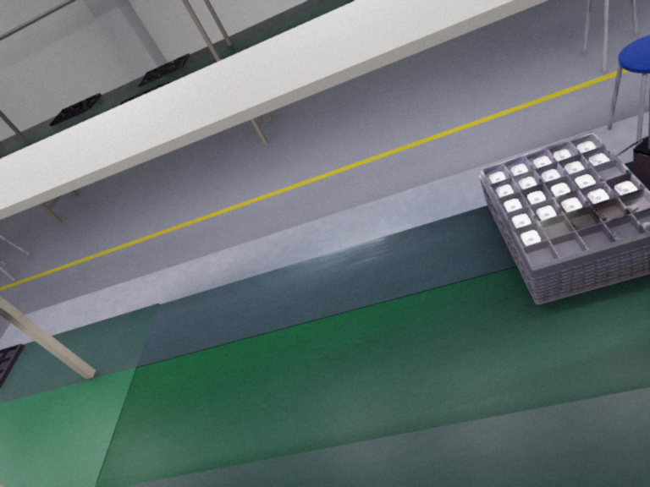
Guess how far pixel <564, 453> is from the lens. (in metres) No need to be exact.
Answer: about 0.94m
Tell me the distance from the viewpoint to pixel <481, 422>. (in metres) No need to be exact.
Answer: about 1.05m
Tell me the distance from the camera to the stool at <639, 51>. (in metres) No need to be exact.
Answer: about 2.24m
How far into the scene is pixel <203, 109>, counting from the camera, in metres? No need to be exact.
Answer: about 0.69m
depth of pixel <360, 337>
(in metres) No need to be exact.
Answer: about 1.35m
I want to know how far pixel <553, 210> is from the camera. (in metres) No need to be exact.
Answer: about 1.24m
need distance pixel <420, 485> to the stool at <639, 51>
(in metres) No need to be exact.
Answer: about 2.23m
How far is pixel <625, 292> from where the picture was taken, in metres? No need to be exact.
Answer: about 1.13m
